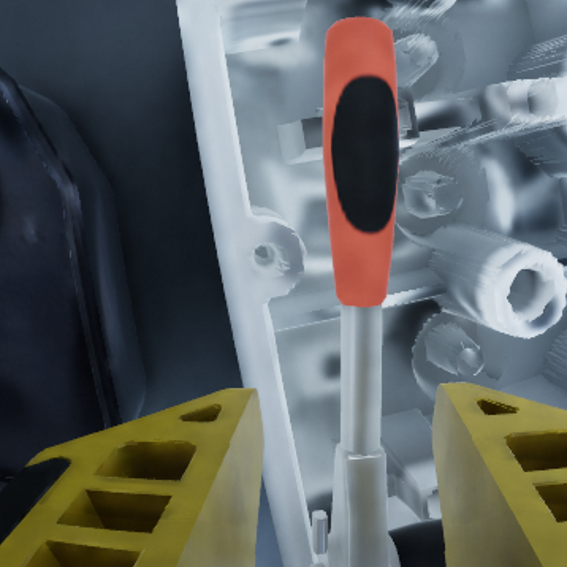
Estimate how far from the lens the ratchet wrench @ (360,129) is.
Estimated at 4.2 inches.
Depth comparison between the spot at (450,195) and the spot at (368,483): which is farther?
The spot at (450,195), it's more distant.
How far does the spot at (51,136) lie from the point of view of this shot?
Its depth is about 8.9 inches.
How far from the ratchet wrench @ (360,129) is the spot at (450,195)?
Straight line: 2.8 inches.
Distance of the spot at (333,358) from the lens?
The camera is 6.6 inches from the spot at (333,358).
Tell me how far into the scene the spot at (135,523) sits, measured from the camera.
2.7 inches, roughly.
